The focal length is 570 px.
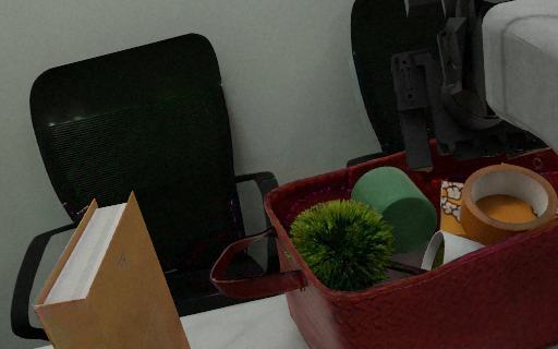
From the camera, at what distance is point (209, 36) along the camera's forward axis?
1.334 metres

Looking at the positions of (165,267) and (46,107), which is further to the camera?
(165,267)

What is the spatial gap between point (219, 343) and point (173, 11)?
846mm

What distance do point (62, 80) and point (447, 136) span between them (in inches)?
41.26

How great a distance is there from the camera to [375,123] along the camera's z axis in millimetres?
1267

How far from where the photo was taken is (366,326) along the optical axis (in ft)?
1.694

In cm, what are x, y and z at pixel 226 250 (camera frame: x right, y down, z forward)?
(-5.9, 8.4, 63.0)

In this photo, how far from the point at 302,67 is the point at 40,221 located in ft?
2.645

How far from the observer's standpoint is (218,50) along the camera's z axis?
1.349 m

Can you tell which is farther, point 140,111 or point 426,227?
point 140,111

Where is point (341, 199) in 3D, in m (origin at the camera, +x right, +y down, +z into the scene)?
(0.081, 0.032, 0.729)

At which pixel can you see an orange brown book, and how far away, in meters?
(130,307), 0.479 meters

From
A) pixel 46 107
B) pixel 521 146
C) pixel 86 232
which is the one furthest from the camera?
pixel 46 107

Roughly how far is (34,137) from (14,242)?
319 millimetres

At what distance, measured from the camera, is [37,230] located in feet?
5.002

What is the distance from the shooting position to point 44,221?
151.5cm

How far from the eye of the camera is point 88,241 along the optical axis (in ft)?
1.619

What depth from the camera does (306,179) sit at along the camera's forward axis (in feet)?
2.352
